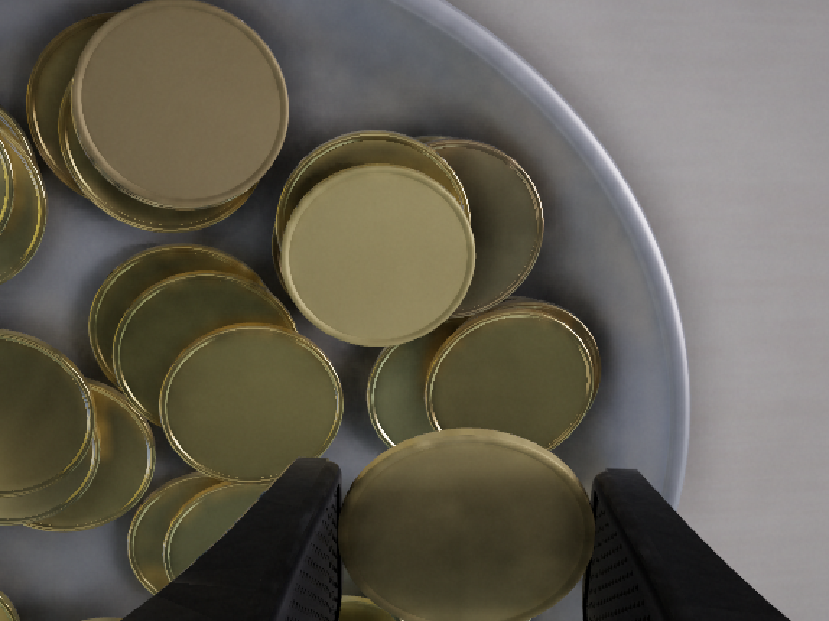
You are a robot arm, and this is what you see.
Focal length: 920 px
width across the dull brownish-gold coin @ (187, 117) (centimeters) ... 3.4
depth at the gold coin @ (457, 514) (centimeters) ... 11.9
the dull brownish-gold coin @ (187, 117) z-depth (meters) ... 0.150
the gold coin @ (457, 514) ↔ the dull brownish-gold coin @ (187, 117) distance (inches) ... 3.1
